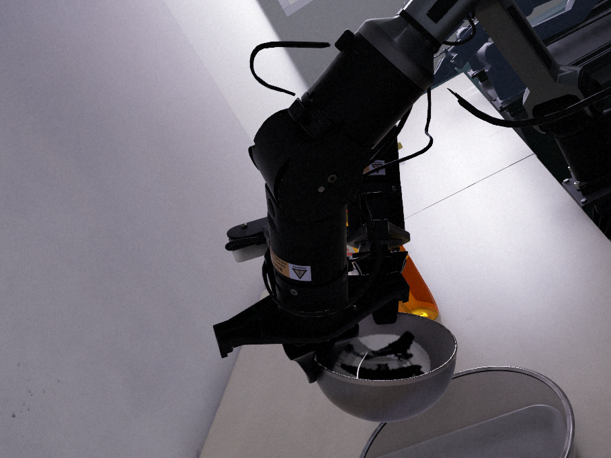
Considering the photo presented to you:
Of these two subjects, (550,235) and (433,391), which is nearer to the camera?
(433,391)

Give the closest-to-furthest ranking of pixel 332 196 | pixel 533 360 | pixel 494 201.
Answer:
1. pixel 332 196
2. pixel 533 360
3. pixel 494 201

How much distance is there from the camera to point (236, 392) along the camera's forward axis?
1.132m

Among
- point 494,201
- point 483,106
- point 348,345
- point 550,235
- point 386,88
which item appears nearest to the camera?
point 386,88

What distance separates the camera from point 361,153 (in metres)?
0.399

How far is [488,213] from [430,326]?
25.46 inches

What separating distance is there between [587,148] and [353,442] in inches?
21.79

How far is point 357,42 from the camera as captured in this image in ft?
1.258

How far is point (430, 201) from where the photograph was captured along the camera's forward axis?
4.826 feet

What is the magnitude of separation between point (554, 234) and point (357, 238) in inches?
19.83

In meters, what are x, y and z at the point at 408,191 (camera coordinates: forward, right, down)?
(1.631, 0.263, -0.097)

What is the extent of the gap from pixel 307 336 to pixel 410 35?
0.238 m

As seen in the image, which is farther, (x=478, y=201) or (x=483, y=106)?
(x=483, y=106)

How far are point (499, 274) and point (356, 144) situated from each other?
66.4 centimetres

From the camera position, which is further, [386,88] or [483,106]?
[483,106]

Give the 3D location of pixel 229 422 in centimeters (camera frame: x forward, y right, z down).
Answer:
(104.8, -12.5, 32.0)

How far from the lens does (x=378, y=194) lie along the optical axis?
0.651m

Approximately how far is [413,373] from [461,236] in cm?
61.3

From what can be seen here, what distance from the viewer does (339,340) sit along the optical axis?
0.512 meters

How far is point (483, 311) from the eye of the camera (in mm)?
920

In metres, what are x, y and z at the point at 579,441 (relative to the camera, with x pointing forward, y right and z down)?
(0.619, 0.267, 0.208)

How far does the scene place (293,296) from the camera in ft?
1.559

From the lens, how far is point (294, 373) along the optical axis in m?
1.075
